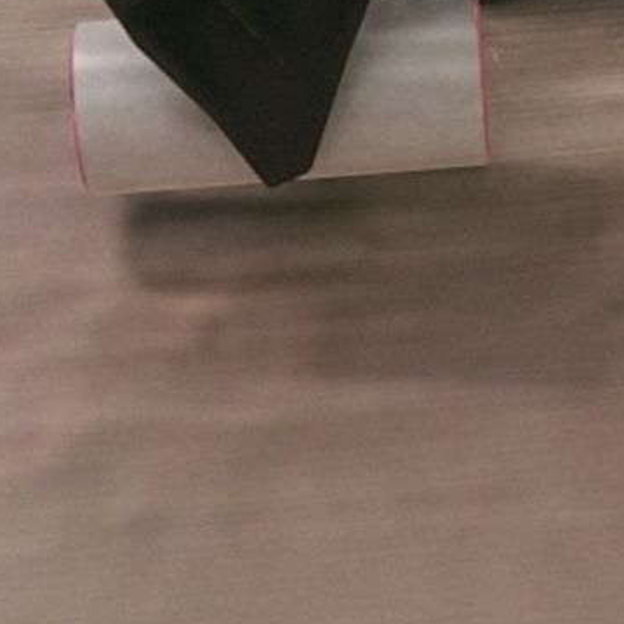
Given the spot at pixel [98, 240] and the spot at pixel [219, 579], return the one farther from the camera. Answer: spot at pixel [98, 240]
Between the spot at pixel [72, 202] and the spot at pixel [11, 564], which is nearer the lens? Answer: spot at pixel [11, 564]
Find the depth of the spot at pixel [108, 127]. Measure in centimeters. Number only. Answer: 72.7
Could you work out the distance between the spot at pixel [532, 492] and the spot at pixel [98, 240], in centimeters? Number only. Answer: 14.8
